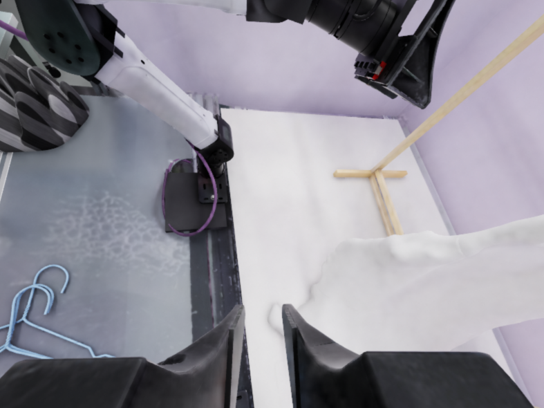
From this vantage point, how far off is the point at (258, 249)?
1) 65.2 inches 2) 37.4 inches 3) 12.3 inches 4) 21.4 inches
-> 4
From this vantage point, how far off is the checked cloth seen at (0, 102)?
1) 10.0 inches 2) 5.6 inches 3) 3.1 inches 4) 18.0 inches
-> 4
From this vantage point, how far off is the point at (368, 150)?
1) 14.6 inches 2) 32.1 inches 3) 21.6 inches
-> 2
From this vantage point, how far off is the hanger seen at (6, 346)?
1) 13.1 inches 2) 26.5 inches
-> 1
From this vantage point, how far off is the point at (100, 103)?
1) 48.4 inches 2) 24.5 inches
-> 2
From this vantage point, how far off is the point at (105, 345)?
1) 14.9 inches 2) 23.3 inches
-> 1
